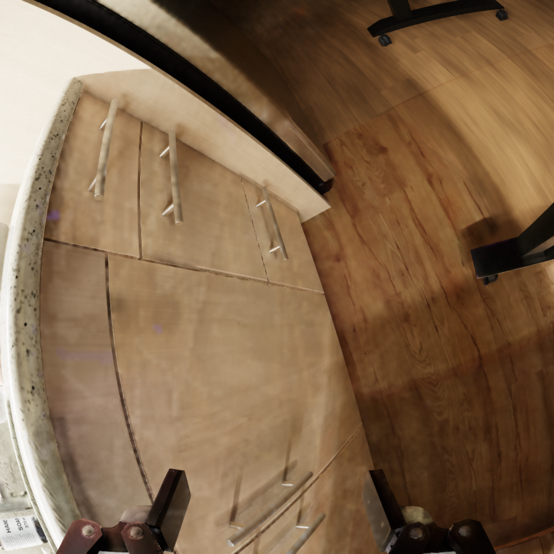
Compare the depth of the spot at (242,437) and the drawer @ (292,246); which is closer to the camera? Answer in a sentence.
Checking the spot at (242,437) against the drawer @ (292,246), the one with less depth is the spot at (242,437).
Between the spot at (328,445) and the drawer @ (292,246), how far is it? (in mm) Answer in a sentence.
The distance separating the drawer @ (292,246) and the spot at (328,445) is roughly 514 millimeters.
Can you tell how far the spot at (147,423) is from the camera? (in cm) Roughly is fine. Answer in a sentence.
The camera sees the spot at (147,423) at a depth of 24 centimeters.
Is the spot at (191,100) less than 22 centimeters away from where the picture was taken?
no
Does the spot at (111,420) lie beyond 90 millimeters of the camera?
yes
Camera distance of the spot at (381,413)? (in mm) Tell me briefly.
The depth of the spot at (381,413) is 764 millimeters.
